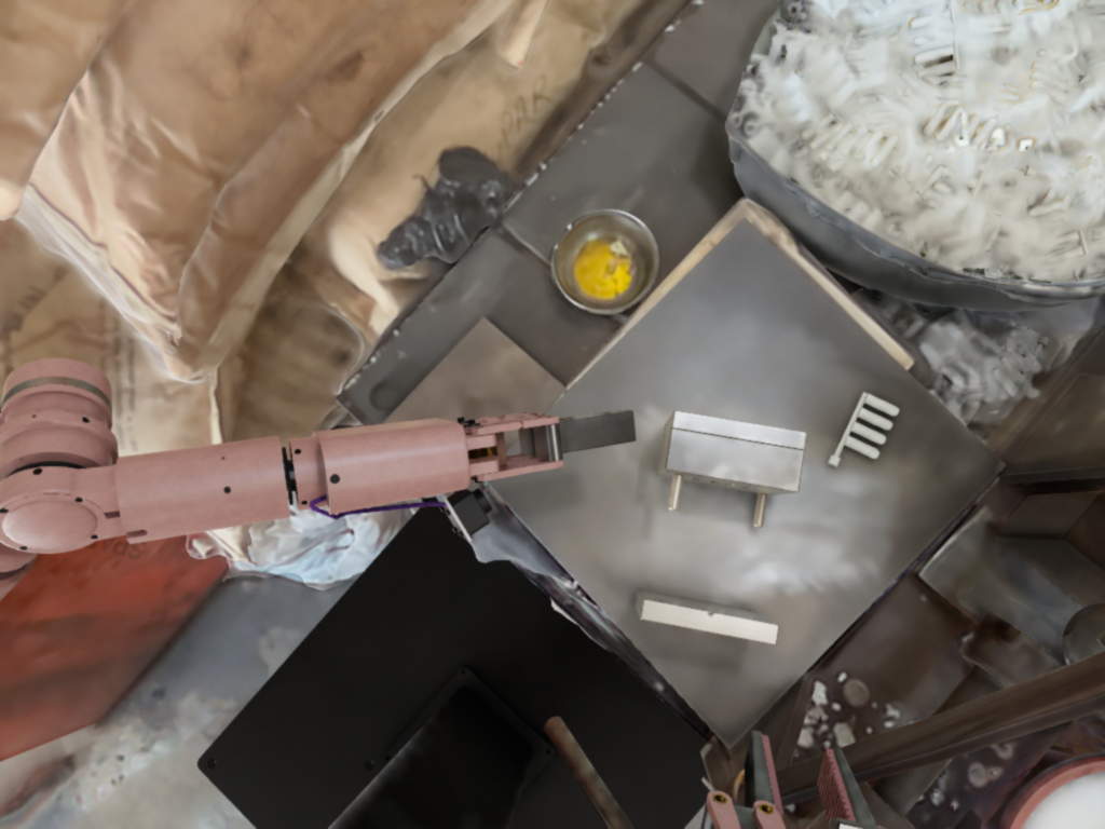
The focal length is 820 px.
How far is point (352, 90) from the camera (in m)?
0.678
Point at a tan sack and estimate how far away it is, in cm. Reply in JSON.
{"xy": [423, 67], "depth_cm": 69.4}
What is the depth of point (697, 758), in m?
1.129
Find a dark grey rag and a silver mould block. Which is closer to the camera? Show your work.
Dark grey rag: pixel (471, 192), depth ≈ 78.4 cm
Silver mould block: pixel (706, 445), depth ≈ 59.8 cm
Depths: 59.8 < 78.4
Closer: silver mould block
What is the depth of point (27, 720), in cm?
126.4
